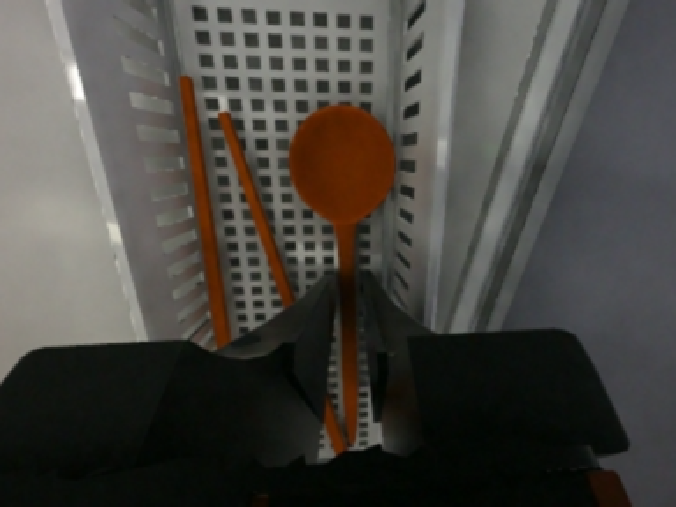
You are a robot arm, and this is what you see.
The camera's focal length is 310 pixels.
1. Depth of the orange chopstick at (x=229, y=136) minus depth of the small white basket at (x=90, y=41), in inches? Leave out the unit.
1.3
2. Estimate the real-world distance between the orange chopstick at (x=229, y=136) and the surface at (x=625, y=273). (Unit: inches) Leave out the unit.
6.9
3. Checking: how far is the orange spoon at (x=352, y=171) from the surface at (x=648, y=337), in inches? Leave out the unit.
5.4
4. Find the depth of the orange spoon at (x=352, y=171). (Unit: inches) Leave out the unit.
5.3
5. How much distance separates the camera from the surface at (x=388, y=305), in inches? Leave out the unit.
4.0
